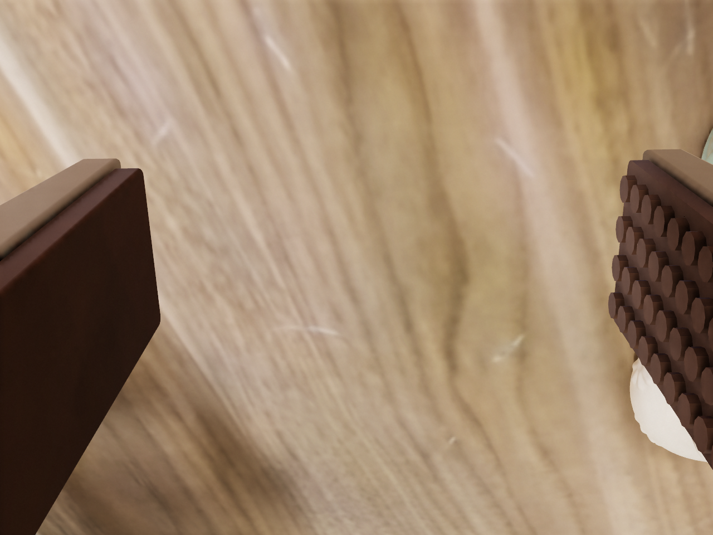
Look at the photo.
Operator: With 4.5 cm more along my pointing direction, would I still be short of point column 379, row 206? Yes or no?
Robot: Yes
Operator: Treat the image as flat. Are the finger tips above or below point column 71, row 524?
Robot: Above
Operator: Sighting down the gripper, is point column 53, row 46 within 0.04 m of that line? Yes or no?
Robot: No
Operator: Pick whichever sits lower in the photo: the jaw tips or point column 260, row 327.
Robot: Point column 260, row 327
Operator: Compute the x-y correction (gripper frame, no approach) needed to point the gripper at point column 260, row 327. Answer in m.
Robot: Left by 0.03 m, down by 0.07 m
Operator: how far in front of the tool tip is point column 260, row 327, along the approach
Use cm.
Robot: About 11 cm
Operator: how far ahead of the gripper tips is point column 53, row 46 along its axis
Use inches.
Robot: About 3 in
